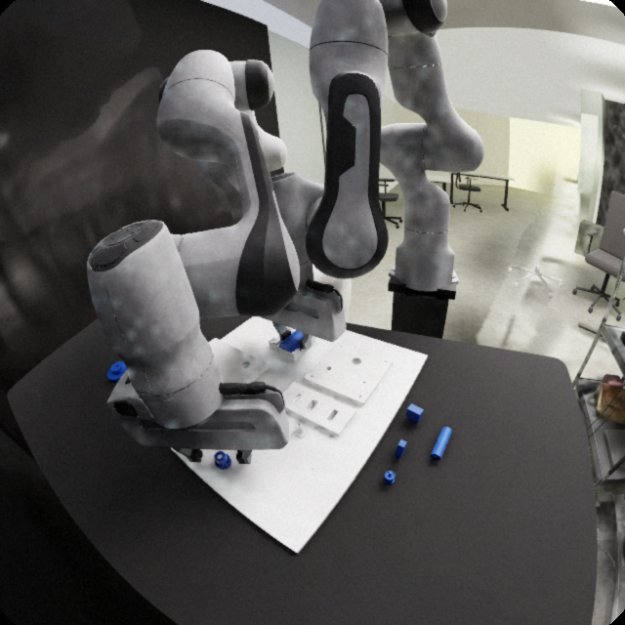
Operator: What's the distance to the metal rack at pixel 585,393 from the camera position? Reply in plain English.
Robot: Maybe 1097 mm.
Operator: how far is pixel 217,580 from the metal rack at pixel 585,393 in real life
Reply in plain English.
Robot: I get 1830 mm.
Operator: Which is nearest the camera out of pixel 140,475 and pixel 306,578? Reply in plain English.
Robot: Pixel 306,578.
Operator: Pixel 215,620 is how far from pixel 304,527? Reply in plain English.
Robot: Around 155 mm.
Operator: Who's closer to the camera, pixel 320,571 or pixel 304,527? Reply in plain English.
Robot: Pixel 320,571.
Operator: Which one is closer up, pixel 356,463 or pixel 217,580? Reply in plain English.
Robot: Pixel 217,580, by the look of it.
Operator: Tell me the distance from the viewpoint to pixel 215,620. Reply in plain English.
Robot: Looks like 177 mm.
